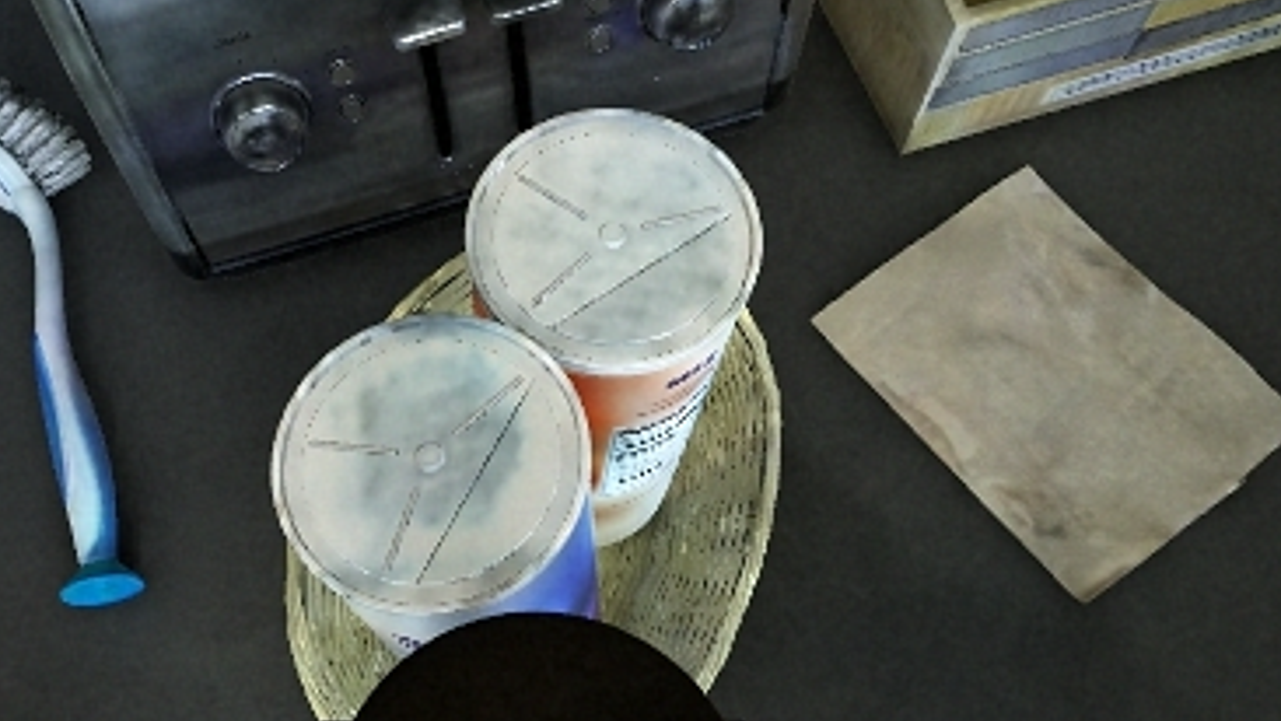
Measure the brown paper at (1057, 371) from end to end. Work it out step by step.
Actual size ≈ 15.7 cm
Edge pixels: (926, 234), (1198, 517)
Size in pixels = √((1198 - 926)² + (517 - 234)²) = 393 px
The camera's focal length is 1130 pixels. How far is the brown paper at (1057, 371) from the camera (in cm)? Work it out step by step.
Distance = focal length · actual size / size in pixels = 1130 · 15.7 / 393 = 45.1 cm
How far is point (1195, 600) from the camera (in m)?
0.43
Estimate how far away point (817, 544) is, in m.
0.45
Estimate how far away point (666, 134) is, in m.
0.30
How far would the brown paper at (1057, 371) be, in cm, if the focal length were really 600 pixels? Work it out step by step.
Distance = focal length · actual size / size in pixels = 600 · 15.7 / 393 = 24.0 cm
